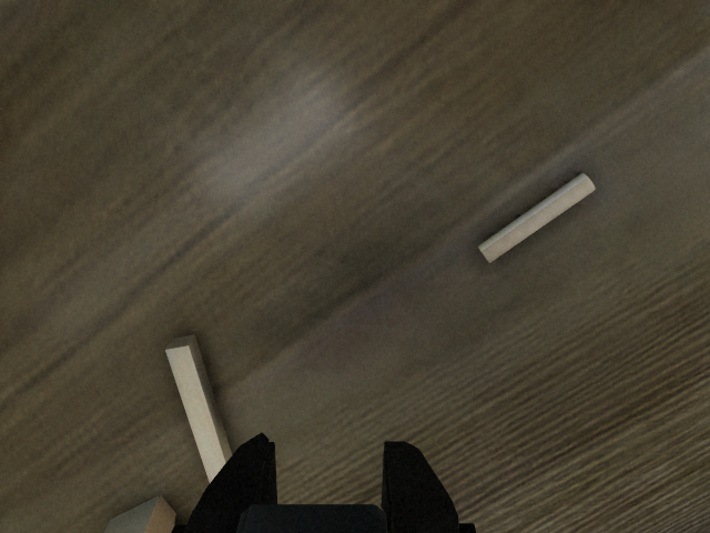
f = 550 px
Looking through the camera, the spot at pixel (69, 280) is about two hundred twenty-two millimetres away.
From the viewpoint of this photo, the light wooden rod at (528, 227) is two hundred ten millimetres away.
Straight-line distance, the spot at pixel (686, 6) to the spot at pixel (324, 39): one hundred twenty-eight millimetres.
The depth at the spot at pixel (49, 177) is two hundred eight millimetres.
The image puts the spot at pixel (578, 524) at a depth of two hundred sixty-nine millimetres.
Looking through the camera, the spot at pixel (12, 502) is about two hundred fifty-eight millimetres away.
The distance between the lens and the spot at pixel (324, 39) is one hundred ninety-four millimetres.
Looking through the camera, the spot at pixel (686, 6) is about one hundred ninety-three millimetres away.
